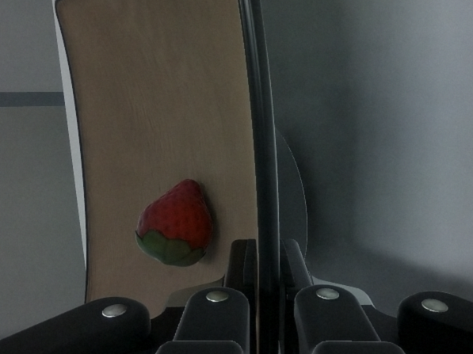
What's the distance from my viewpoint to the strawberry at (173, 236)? ~7.4 inches
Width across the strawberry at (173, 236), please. ~1.2 inches
